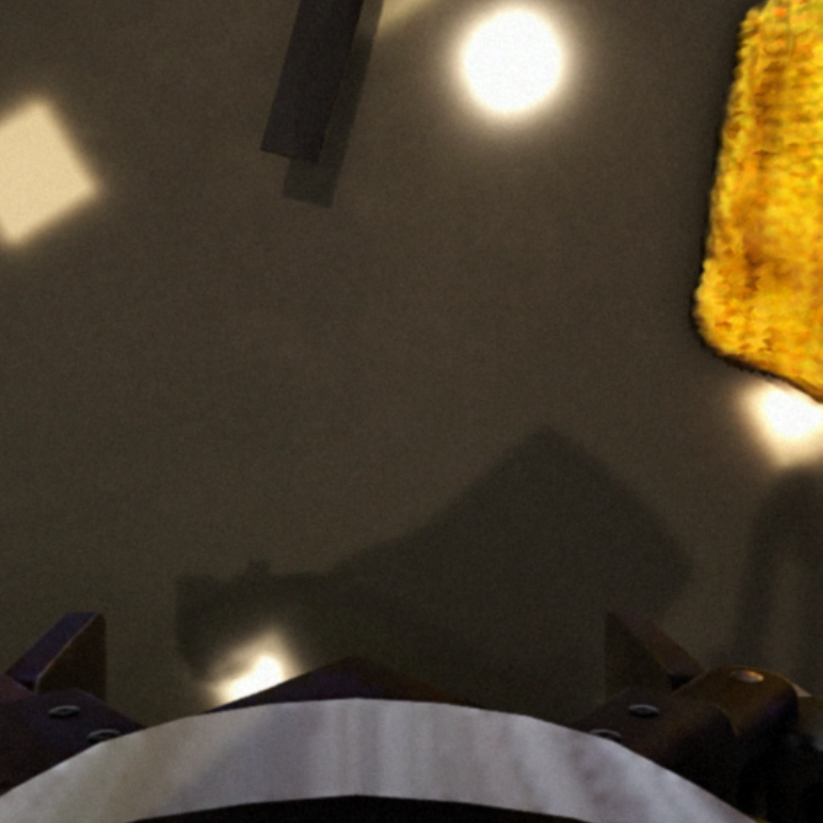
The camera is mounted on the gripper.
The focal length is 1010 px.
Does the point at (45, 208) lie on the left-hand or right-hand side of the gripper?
left
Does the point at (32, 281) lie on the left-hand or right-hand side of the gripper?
left
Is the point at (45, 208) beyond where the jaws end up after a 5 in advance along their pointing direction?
yes
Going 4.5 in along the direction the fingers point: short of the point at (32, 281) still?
yes
